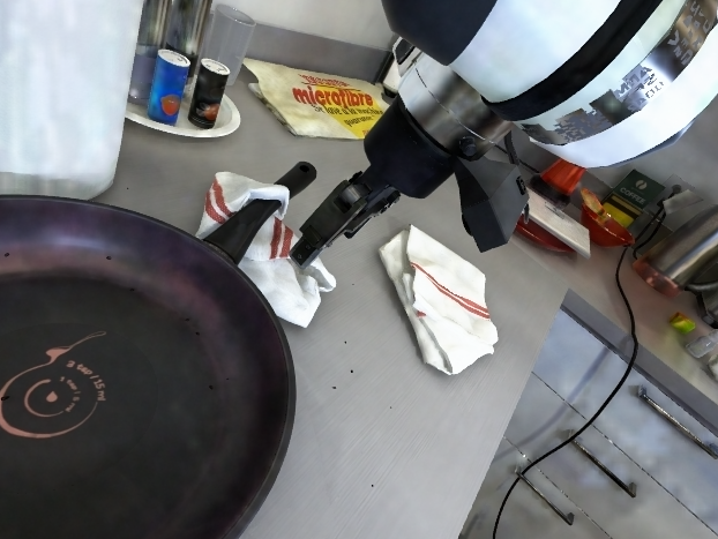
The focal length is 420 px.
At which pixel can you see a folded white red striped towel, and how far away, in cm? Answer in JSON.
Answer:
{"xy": [432, 274], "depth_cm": 61.4}

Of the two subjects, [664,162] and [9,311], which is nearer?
[9,311]

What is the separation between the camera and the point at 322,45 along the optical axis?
102.2cm

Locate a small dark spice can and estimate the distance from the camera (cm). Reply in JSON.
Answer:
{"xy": [214, 83], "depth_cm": 60.2}

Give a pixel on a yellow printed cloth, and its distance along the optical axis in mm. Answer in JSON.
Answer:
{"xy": [319, 110], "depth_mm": 890}

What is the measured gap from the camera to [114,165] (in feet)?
1.486

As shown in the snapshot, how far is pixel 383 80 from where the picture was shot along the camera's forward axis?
125.2cm

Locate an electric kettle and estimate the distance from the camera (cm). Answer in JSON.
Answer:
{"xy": [692, 247], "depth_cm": 105.7}

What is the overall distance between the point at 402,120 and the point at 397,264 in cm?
31.7

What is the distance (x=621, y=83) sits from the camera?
180mm

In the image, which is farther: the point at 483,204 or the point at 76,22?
the point at 76,22

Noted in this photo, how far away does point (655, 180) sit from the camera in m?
1.214

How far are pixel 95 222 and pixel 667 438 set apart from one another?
3.518ft

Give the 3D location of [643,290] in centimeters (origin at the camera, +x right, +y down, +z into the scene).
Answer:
(71.6, 5.2, 107.6)

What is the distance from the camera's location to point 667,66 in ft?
0.578

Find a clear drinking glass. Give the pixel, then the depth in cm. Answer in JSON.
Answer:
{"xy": [233, 46], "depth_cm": 74.8}

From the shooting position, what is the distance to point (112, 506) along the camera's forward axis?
0.265 meters

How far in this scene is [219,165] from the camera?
0.599 m

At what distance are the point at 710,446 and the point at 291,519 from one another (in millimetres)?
912

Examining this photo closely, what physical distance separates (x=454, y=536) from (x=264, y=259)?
0.308 m

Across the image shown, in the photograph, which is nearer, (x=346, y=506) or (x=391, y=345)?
(x=346, y=506)

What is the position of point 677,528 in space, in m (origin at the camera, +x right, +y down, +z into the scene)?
(0.684, 0.556, 0.924)
